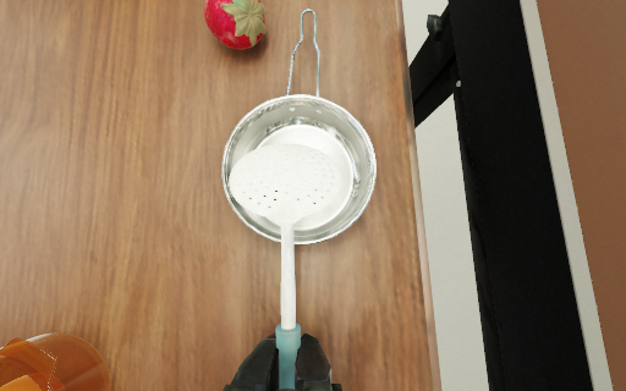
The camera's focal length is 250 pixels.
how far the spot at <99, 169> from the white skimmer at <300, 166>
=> 0.155 m
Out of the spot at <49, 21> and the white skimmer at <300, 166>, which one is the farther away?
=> The spot at <49, 21>
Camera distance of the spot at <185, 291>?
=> 0.169 m
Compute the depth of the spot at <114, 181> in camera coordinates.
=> 0.178 m
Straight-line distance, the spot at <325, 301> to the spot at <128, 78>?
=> 0.222 m
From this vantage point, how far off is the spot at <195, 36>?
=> 0.195 m
